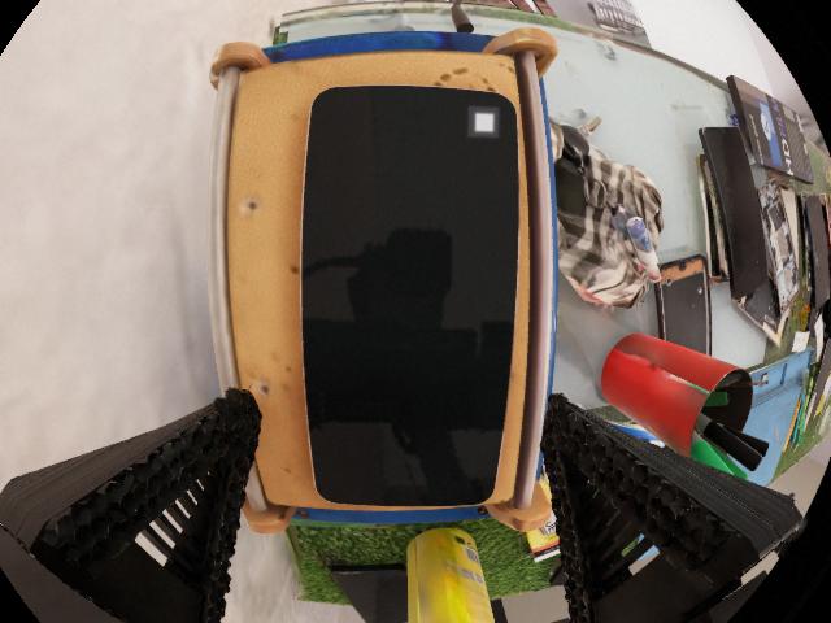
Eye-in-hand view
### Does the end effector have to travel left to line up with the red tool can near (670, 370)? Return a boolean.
False

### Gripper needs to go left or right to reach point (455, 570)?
Right.

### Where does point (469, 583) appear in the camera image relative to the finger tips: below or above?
Below.

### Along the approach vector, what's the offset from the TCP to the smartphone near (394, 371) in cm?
1.8 cm.

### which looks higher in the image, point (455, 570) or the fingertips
The fingertips.

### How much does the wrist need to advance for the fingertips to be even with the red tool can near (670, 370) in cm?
5.8 cm.

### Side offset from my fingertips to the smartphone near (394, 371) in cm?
Left 0.2 cm.

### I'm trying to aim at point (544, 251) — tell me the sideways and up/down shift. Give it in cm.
Right 5.3 cm, up 3.9 cm.

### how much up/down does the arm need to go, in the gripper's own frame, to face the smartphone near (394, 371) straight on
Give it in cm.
Up 0.3 cm.

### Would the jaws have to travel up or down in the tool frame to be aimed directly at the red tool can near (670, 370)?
Down.

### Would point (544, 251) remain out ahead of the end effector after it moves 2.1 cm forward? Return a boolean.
True

